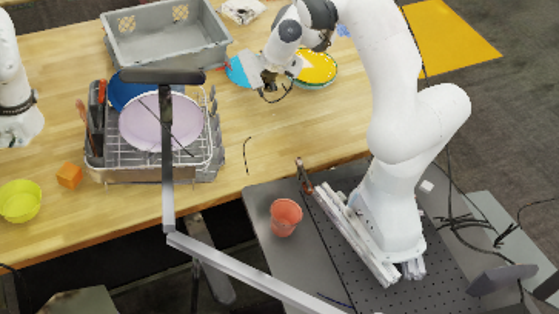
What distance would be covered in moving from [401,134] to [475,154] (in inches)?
71.18

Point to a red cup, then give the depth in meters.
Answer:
(288, 219), 1.452 meters

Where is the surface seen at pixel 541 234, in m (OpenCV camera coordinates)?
(1.110, 0.328, 2.533)

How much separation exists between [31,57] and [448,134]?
1380 mm

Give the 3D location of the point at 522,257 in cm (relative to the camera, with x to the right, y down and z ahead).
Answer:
(66.0, 27.4, 161.9)

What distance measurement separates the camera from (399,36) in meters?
1.10

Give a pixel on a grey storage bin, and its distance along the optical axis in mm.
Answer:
[164,33], 1924 mm

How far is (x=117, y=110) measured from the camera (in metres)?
1.57

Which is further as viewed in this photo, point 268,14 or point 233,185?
point 268,14

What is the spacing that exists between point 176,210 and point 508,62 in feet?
8.07

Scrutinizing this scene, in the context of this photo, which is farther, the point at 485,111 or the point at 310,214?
the point at 485,111

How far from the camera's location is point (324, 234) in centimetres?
144.1

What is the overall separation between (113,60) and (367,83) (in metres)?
0.89

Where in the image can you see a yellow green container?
(19, 197)

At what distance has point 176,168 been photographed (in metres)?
1.44

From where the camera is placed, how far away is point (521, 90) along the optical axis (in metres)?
3.11

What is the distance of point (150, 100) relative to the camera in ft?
4.63

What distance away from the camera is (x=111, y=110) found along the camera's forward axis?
1.63 m

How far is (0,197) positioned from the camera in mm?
1378

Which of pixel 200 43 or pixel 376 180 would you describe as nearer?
pixel 376 180
